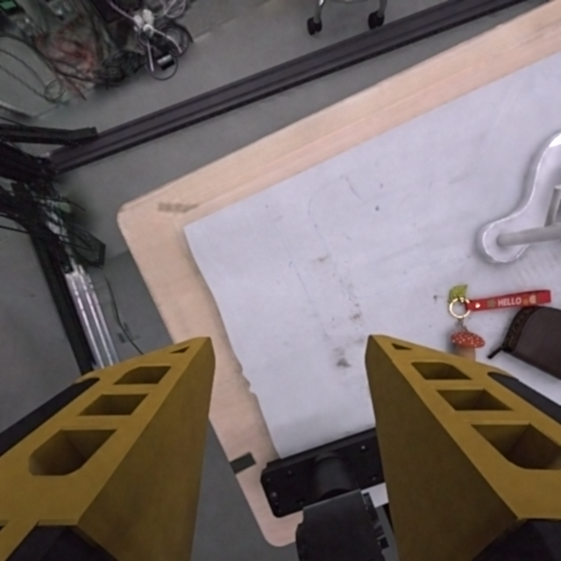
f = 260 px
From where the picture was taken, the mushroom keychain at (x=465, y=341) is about 35 centimeters away.
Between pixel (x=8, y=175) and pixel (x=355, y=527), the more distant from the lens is pixel (x=8, y=175).
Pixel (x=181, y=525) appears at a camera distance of 6 centimeters.
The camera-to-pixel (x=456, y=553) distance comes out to 4 centimeters.
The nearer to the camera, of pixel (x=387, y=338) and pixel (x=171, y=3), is pixel (x=387, y=338).
